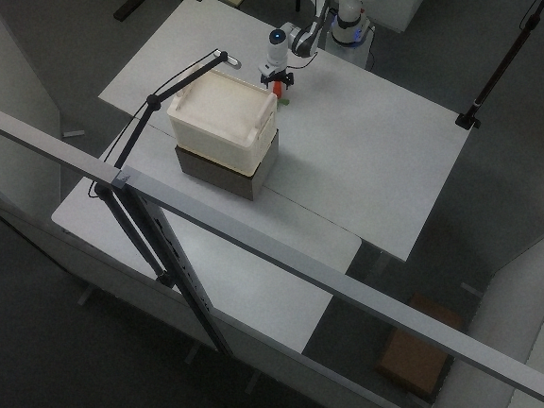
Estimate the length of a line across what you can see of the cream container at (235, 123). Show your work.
Actual size ~ 41.7 cm
Opposite edges: (173, 97), (272, 139)
Size in pixels = sqrt((272 - 173)**2 + (139 - 97)**2) = 108 px
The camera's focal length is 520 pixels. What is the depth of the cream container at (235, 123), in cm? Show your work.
Depth = focal length * actual size / size in pixels = 520 * 41.7 / 108 = 200.8 cm
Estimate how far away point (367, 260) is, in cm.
298.7
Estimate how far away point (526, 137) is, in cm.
336.1
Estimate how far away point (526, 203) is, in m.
3.169
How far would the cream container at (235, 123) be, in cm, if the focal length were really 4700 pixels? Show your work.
Depth = focal length * actual size / size in pixels = 4700 * 41.7 / 108 = 1814.7 cm
